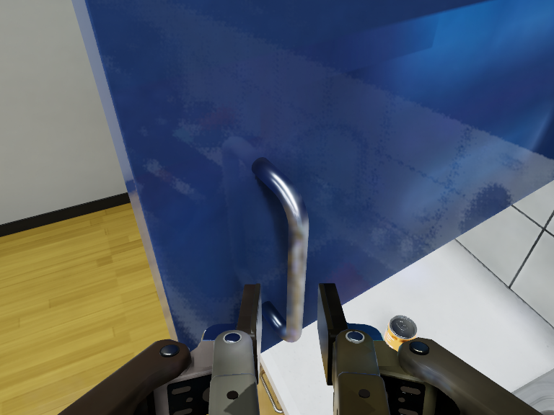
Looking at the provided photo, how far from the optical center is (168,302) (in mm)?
196

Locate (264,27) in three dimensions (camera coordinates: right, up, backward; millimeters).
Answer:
(-4, 61, -143)

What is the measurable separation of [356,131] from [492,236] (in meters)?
0.974

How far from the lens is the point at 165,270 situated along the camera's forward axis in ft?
0.599

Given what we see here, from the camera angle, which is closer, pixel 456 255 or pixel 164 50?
pixel 164 50

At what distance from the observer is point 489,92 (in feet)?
0.829

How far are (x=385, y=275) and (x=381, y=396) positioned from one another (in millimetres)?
226

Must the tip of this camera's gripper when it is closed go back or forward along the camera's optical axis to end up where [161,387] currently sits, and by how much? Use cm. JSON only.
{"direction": "back", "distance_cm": 5.6}

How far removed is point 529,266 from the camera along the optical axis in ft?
3.147

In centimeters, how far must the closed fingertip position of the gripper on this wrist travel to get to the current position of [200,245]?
4.7

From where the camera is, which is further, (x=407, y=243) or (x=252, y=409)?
(x=407, y=243)

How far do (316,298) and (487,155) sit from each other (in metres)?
0.160

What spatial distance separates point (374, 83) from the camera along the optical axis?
0.625 ft

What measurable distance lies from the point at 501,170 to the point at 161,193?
282mm

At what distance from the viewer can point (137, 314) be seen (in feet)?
6.496

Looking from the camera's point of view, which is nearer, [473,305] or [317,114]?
[317,114]

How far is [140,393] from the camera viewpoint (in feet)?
0.364

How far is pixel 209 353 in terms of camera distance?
133 millimetres

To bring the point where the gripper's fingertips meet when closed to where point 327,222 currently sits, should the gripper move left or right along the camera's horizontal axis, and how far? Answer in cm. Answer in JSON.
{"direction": "right", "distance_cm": 2.3}

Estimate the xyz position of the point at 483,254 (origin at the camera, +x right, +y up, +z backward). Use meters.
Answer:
(0.531, -0.121, -1.078)

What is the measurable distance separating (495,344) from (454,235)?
2.325 ft

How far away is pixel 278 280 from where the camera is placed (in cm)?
23.9

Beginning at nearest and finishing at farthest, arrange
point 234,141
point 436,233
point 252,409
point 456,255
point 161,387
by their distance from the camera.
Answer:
point 252,409 → point 161,387 → point 234,141 → point 436,233 → point 456,255

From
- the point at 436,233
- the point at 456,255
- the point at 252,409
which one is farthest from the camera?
the point at 456,255

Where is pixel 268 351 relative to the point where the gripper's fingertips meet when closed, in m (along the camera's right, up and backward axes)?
(-0.023, -0.268, -0.723)

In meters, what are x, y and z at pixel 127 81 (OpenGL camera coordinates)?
(-0.045, 0.038, -0.127)

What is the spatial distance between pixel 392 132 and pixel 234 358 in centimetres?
14.8
